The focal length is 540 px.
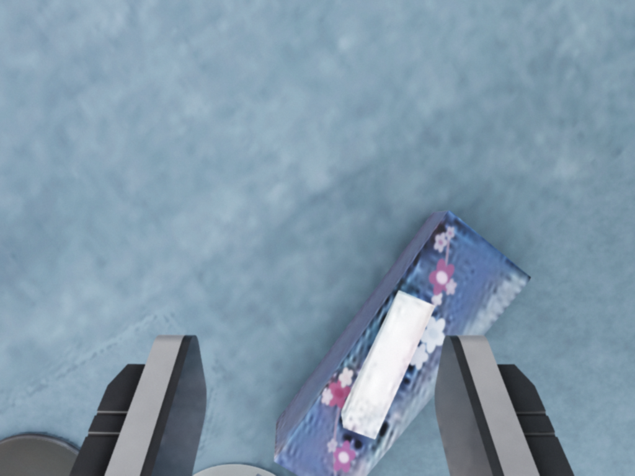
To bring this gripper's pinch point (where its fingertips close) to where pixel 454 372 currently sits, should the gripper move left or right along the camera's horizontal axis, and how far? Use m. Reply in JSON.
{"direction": "right", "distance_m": 0.024}

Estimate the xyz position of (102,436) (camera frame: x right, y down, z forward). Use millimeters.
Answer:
(-35, 32, 86)

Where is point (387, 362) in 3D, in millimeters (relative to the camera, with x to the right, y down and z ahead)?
(35, 63, 270)

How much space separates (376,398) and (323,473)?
0.058m

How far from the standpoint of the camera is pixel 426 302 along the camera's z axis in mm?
269

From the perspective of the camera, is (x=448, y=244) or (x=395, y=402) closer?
(x=448, y=244)

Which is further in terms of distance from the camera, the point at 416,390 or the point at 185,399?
the point at 416,390

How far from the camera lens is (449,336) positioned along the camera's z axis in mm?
99

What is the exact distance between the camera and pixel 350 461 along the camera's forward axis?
29.4 cm

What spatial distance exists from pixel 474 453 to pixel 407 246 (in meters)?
0.216

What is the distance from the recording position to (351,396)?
10.99 inches

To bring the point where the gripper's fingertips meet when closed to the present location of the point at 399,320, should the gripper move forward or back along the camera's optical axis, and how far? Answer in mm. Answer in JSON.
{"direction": "forward", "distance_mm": 161}

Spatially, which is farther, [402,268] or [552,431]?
[402,268]

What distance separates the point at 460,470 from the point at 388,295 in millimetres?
177

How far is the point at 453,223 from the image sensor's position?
258 mm

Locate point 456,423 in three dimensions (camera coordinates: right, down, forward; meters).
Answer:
(0.025, 0.033, 0.095)

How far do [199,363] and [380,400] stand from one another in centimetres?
19.0

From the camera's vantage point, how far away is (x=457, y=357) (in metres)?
0.094

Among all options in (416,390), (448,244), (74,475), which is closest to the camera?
(74,475)

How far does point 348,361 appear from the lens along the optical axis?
0.912 ft

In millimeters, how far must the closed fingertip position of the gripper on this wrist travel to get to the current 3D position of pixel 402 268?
174

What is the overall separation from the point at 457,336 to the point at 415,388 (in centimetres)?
19.4

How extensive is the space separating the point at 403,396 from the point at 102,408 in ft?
0.710

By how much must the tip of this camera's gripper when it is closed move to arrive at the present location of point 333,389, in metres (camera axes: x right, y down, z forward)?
(0.008, 0.052, 0.179)

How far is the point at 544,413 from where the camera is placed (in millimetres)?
90

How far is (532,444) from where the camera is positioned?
8.5 cm

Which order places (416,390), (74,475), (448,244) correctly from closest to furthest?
(74,475), (448,244), (416,390)
